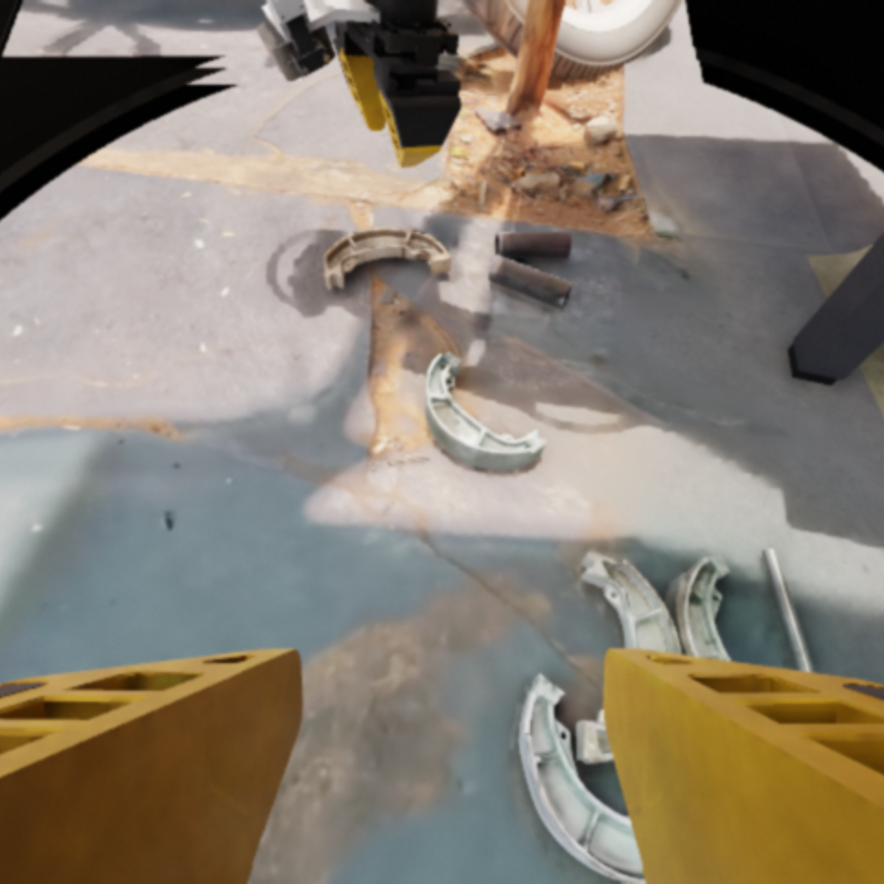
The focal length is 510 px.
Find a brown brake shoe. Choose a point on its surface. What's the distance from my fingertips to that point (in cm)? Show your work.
Where the fingertips would meet: at (450, 679), depth ≈ 8.8 cm
Brown brake shoe: at (389, 242), depth ≈ 53.0 cm
Forward = object depth - fingertip depth = 53.0 - 8.8 = 44.2 cm
Right of the fingertips ≈ -8.5 cm
Down from the fingertips ≈ -24.9 cm
Total distance = √(forward² + right² + down²) = √(44.2² + (-8.5)² + (-24.9)²) = 51.4 cm
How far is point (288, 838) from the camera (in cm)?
27.1
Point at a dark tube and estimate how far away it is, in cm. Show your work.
Pixel: (503, 242)
Edges: (495, 244), (570, 244)
Size in the image = 570 - 495 = 75 px
Real size ≈ 8.0 cm
Distance = focal length × real size / size in the image = 510 × 8.0 / 75 = 54.4 cm
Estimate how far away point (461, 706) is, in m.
0.313
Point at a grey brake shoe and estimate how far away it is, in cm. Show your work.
Pixel: (448, 420)
Edges: (425, 380), (521, 467)
Size in the image = √((521 - 425)² + (467 - 380)²) = 130 px
Real size ≈ 10.6 cm
Distance = focal length × real size / size in the image = 510 × 10.6 / 130 = 41.6 cm
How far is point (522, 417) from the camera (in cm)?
43.9
